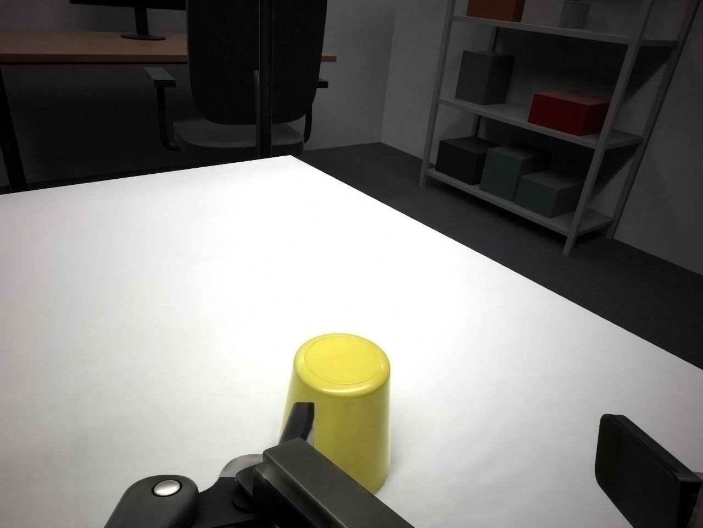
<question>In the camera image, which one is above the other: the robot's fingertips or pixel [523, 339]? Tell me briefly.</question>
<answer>Pixel [523, 339] appears above the robot's fingertips in the camera image.</answer>
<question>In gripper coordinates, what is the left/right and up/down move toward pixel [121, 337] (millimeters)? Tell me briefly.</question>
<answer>You'd move 233 millimeters to the left and 53 millimeters down.</answer>
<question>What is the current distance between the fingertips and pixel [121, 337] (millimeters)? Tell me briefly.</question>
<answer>Around 352 millimeters to pixel [121, 337].</answer>
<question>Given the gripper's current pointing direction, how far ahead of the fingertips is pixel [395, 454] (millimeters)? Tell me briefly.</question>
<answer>About 171 millimeters, forward only.</answer>
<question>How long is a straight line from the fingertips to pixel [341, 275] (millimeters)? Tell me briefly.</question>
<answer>About 399 millimeters from pixel [341, 275].</answer>
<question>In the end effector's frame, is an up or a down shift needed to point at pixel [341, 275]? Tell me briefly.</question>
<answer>Move down.</answer>
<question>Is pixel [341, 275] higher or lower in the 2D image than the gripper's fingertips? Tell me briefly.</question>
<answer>Pixel [341, 275] is higher in the 2D image.</answer>
